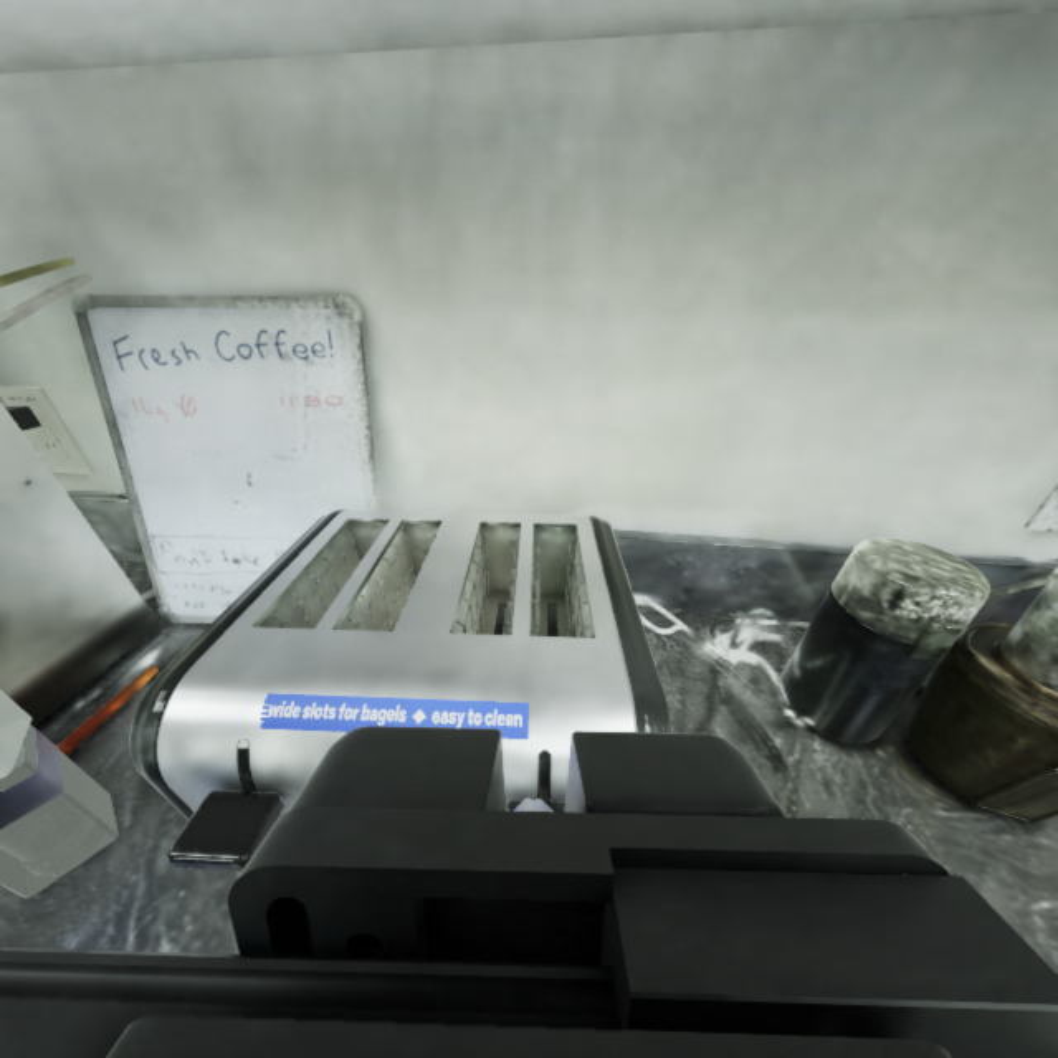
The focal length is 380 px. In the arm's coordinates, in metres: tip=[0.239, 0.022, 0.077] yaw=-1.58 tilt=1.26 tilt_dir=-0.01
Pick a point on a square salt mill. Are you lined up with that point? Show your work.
Square salt mill: pixel (40, 845)
Spot straight below the gripper: (531, 859)
Offset right in the image ~ -0.323 m
Offset up in the image ~ 0.038 m
Image right, in the arm's axes = (cos(yaw), sin(yaw)) = (cos(-1.58), sin(-1.58)) = (-0.009, -1.000)
Image up, in the arm's axes = (-sin(yaw), cos(yaw)) = (1.000, -0.009)
Move = offset right * image right + offset up * image up = -0.323 * (-0.009, -1.000) + 0.038 * (1.000, -0.009) = (0.041, 0.323) m
Target = tip + move = (0.239, 0.022) + (0.041, 0.323) = (0.280, 0.345) m
Distance to move = sqrt(0.041**2 + 0.323**2) = 0.326 m
Lined up (within 0.02 m)? 0.326 >= 0.02, so no
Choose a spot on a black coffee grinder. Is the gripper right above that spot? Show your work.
Black coffee grinder: pixel (915, 590)
Spot straight below the gripper: (531, 859)
Offset right in the image ~ 0.275 m
Offset up in the image ~ 0.153 m
Image right, in the arm's axes = (cos(yaw), sin(yaw)) = (cos(-1.58), sin(-1.58)) = (-0.009, -1.000)
Image up, in the arm's axes = (-sin(yaw), cos(yaw)) = (1.000, -0.009)
Move = offset right * image right + offset up * image up = 0.275 * (-0.009, -1.000) + 0.153 * (1.000, -0.009) = (0.151, -0.276) m
Target = tip + move = (0.239, 0.022) + (0.151, -0.276) = (0.390, -0.254) m
Distance to move = sqrt(0.151**2 + (-0.276)**2) = 0.315 m
Lined up (within 0.02 m)? 0.315 >= 0.02, so no
